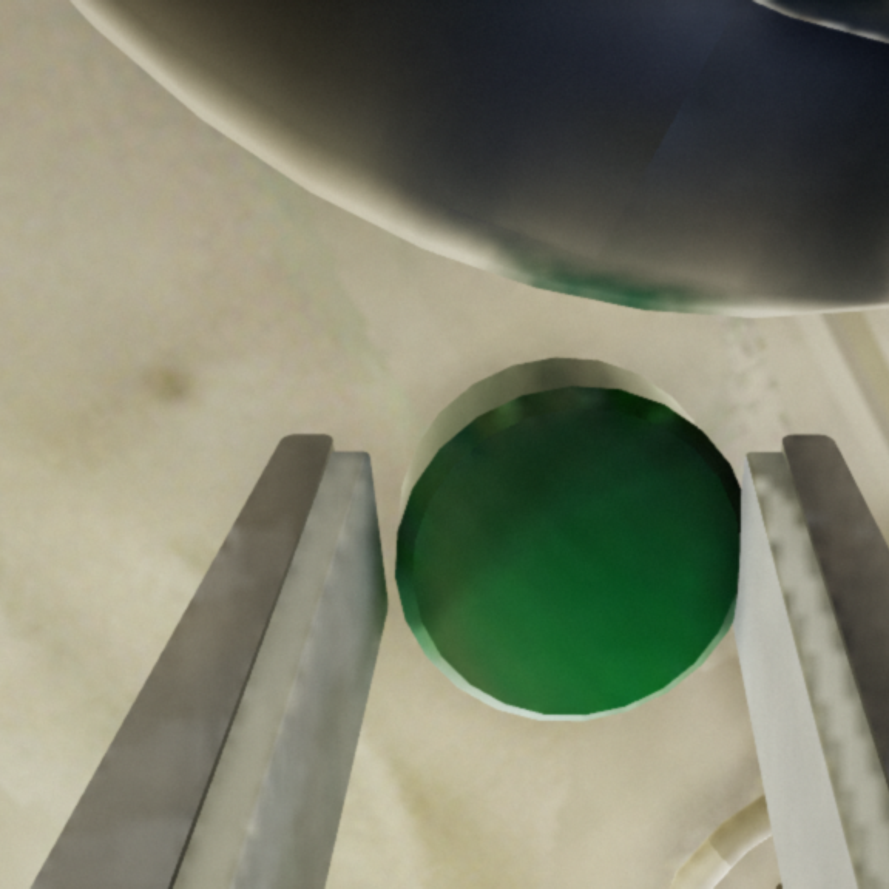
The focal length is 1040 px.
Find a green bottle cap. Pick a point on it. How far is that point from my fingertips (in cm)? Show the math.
Where the fingertips would meet: at (558, 529), depth ≈ 9.2 cm
Green bottle cap: at (632, 571), depth ≈ 8.9 cm
Ahead = object depth - fingertip depth = 8.9 - 9.2 = -0.3 cm
Right of the fingertips ≈ 0.6 cm
Down from the fingertips ≈ 0.3 cm
Total distance = √(ahead² + right² + down²) = √((-0.3)² + 0.6² + 0.3²) = 0.7 cm
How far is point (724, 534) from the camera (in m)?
0.09
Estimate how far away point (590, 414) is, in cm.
8.4
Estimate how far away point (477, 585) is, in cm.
8.7
